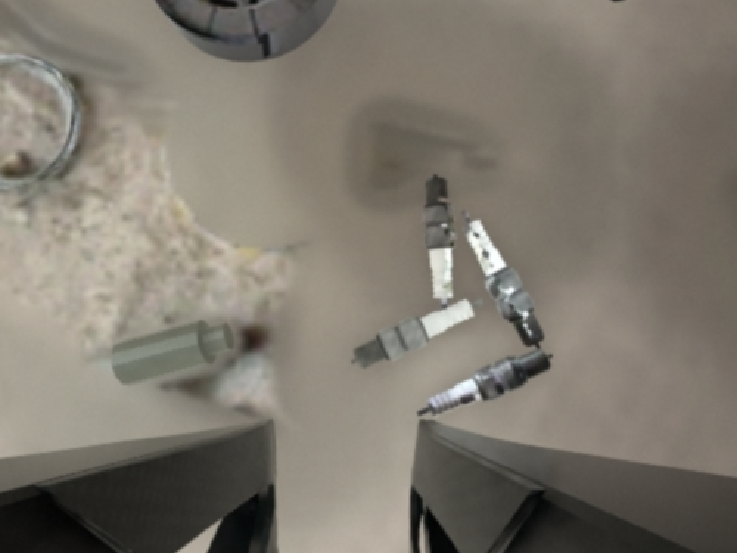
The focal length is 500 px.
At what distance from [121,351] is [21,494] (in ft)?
0.900

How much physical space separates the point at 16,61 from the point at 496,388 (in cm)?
35.0

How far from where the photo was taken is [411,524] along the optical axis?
0.075 meters

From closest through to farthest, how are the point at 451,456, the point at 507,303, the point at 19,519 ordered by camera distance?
1. the point at 19,519
2. the point at 451,456
3. the point at 507,303

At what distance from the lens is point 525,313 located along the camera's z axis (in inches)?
10.67

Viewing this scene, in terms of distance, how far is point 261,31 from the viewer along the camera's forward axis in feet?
0.928

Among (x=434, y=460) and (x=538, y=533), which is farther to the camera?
(x=434, y=460)

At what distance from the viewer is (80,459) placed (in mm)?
40

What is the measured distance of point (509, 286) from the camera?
271mm

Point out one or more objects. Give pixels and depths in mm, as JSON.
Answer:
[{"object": "spark plug", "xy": [441, 221], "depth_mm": 277}, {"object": "small socket", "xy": [146, 363], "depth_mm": 274}]

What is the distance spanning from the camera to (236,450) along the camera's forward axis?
6.1 centimetres

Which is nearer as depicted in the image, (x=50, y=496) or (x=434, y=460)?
(x=50, y=496)

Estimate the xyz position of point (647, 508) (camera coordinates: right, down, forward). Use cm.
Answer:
(1.4, 1.1, 2.4)

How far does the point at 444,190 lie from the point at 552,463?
0.823 ft

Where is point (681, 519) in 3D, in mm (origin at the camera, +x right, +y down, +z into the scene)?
(14, 11, 22)

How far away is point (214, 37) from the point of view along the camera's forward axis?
28.4 cm

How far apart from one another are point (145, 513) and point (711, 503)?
3.8cm

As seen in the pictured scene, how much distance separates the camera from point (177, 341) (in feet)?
0.897
